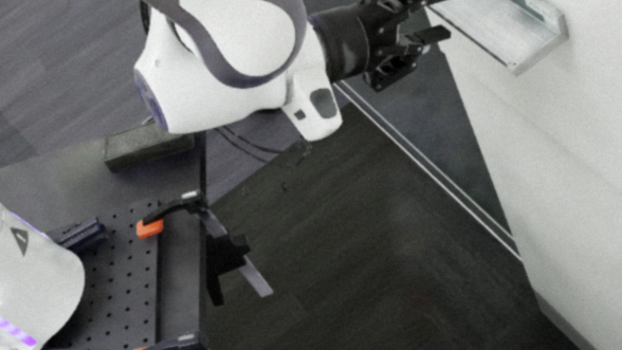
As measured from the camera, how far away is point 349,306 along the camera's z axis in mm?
2212

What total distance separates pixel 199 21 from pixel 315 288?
61.62 inches

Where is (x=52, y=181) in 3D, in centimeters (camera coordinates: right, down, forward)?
(-36.8, 0.9, 133.8)

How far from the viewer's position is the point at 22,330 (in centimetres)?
106.5

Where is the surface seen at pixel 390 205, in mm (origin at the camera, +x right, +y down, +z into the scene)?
(200, 77, 2350)

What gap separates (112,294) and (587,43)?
624 millimetres

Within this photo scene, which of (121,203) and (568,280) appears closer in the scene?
(121,203)

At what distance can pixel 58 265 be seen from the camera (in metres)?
1.098

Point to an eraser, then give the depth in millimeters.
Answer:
(145, 140), 1272 millimeters

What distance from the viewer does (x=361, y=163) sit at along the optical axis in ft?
8.111

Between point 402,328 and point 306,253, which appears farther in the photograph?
point 306,253

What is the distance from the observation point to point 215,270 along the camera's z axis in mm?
1256

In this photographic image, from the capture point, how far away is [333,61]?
948mm

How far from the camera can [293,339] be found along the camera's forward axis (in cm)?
221.2

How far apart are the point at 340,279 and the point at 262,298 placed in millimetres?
203

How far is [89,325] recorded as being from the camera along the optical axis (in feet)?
3.707

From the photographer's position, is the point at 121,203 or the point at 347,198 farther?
the point at 347,198

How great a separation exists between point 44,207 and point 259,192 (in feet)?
4.114
